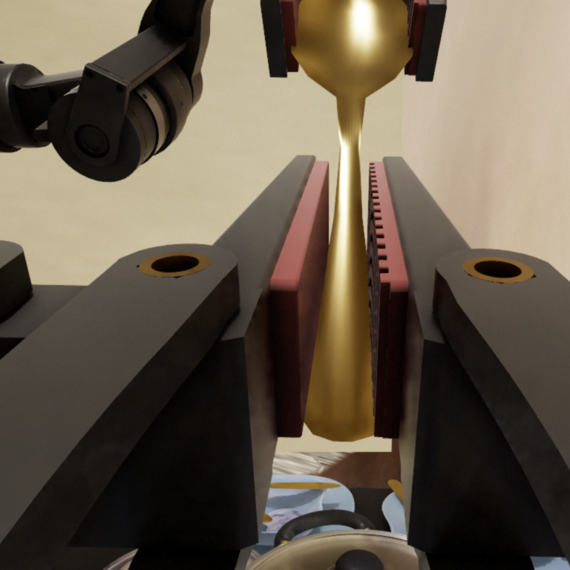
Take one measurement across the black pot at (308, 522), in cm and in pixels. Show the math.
Physical span ≈ 9.7 cm
Edge pixels: (276, 532), (365, 517)
Apparent span = √((365 - 276)² + (532 - 517)²) = 90 px
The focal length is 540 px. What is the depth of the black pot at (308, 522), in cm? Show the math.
Distance = focal length × physical span / apparent span = 540 × 9.7 / 90 = 58.2 cm
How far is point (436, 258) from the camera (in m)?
0.063
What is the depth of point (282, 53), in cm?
14.2
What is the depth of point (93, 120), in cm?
36.7
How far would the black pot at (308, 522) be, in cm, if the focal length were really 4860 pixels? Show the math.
Distance = focal length × physical span / apparent span = 4860 × 9.7 / 90 = 523.8 cm
